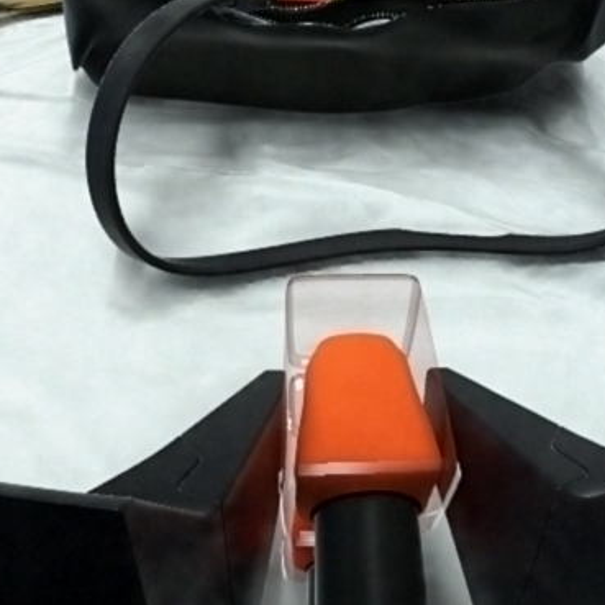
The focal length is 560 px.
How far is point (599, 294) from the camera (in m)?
0.186
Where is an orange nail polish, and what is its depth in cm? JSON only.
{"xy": [376, 374], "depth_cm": 9.0}
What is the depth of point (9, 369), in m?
0.164
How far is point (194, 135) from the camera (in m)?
0.280
